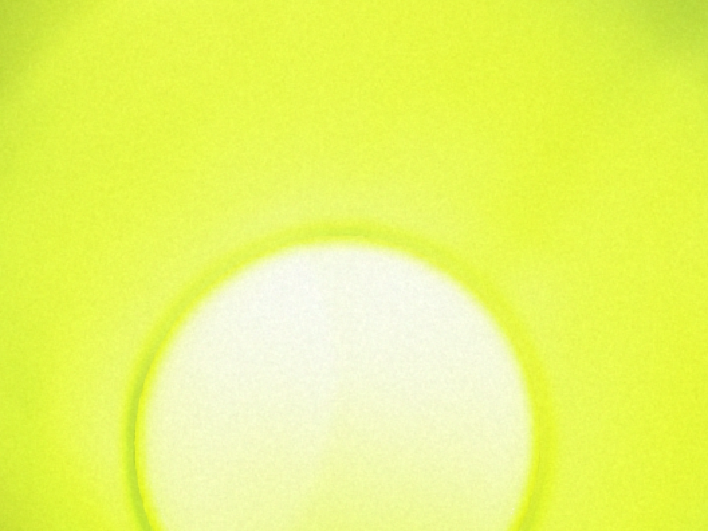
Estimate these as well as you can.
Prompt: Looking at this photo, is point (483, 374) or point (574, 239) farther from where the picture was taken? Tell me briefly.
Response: Looks like point (483, 374).

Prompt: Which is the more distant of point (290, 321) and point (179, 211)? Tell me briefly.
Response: Looks like point (290, 321).

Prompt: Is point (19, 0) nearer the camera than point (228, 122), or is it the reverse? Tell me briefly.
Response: Point (19, 0) is closest.

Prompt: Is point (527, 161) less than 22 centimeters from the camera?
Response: Yep

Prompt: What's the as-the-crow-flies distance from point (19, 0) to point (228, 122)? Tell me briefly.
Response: roughly 4.1 centimeters

